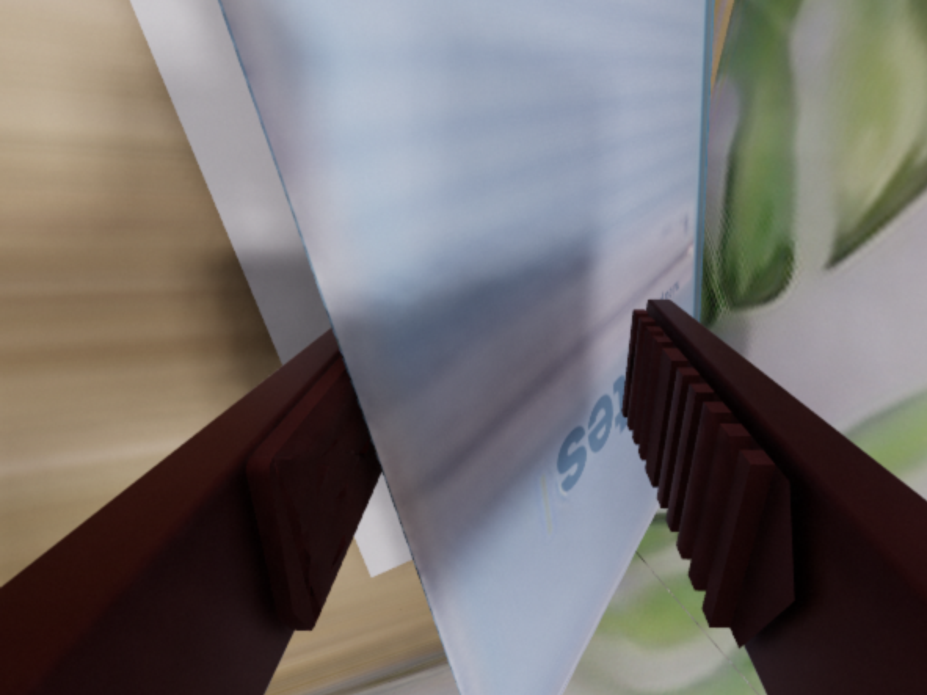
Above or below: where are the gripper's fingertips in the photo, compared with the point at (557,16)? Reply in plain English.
In the photo, the gripper's fingertips are below the point at (557,16).
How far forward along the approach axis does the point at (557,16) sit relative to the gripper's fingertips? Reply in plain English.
15 millimetres.
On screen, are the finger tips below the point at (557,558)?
No.
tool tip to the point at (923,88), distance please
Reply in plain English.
It's 148 millimetres.
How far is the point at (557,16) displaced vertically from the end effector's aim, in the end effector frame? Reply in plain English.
55 millimetres up.
